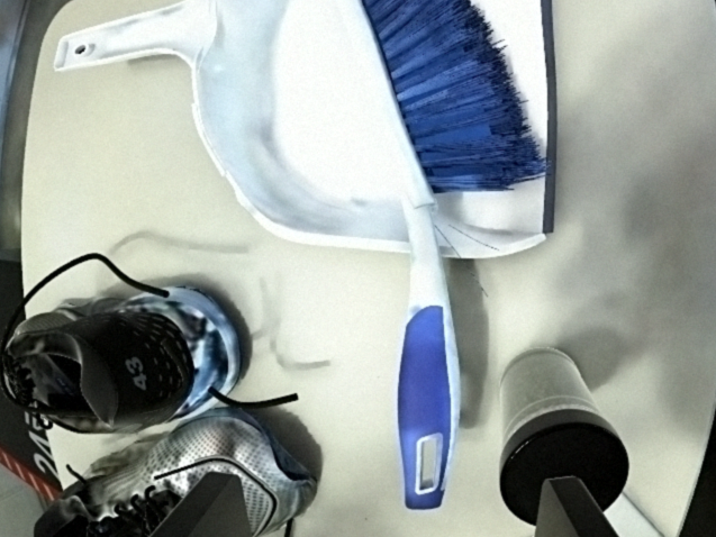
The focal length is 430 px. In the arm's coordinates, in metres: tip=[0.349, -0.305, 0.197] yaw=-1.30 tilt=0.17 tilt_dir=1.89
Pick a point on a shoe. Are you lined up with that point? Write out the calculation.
Shoe: pixel (115, 371)
Spot straight below the gripper: (449, 350)
Error right in the picture ≈ -0.160 m
Error up in the picture ≈ -0.018 m
Picture right, in the arm's axes = (cos(yaw), sin(yaw)) = (cos(-1.30), sin(-1.30)) = (0.267, -0.964)
Picture up, in the arm's axes = (-sin(yaw), cos(yaw)) = (0.964, 0.267)
Move = error right × picture right + error up × picture up = -0.160 × (0.267, -0.964) + (-0.018) × (0.964, 0.267) = (-0.060, 0.149) m
Target = tip + move = (0.349, -0.305) + (-0.060, 0.149) = (0.289, -0.156) m
Length of the move = √((-0.060)² + 0.149²) = 0.161 m
Lined up (within 0.02 m)? 0.161 ≥ 0.02, so no
